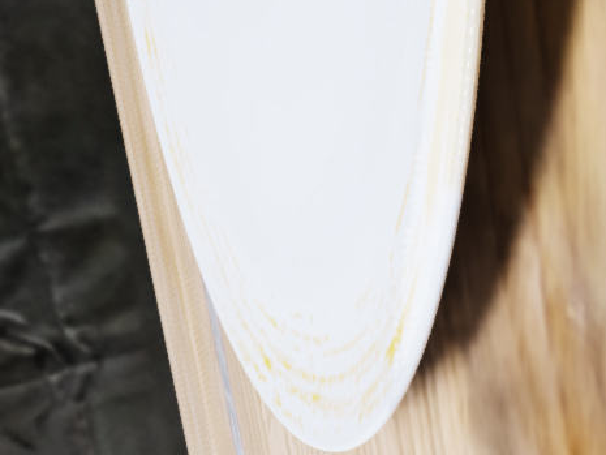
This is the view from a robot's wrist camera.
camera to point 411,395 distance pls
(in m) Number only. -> 0.148
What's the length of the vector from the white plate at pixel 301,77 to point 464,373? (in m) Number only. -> 0.077
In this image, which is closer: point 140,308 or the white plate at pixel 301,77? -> white plate at pixel 301,77
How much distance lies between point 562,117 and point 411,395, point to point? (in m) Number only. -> 0.077
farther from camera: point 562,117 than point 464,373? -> No.
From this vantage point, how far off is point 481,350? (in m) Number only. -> 0.117
